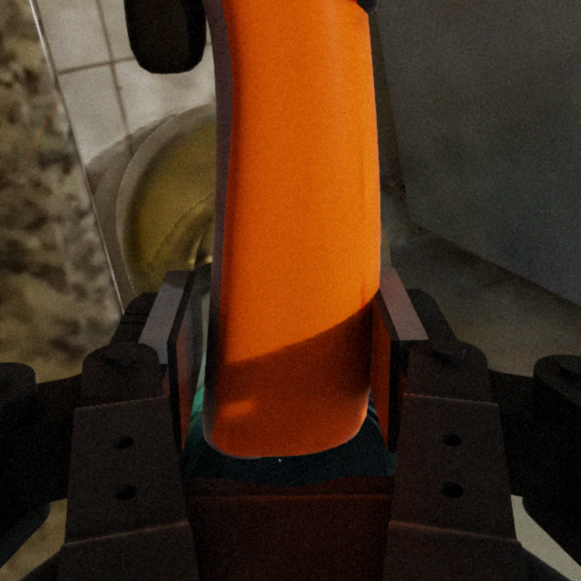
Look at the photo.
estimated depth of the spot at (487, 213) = 104.4 centimeters.
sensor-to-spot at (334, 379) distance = 14.1 centimeters.
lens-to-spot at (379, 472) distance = 61.9 centimeters.
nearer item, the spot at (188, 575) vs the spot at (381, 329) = The spot at (188, 575).
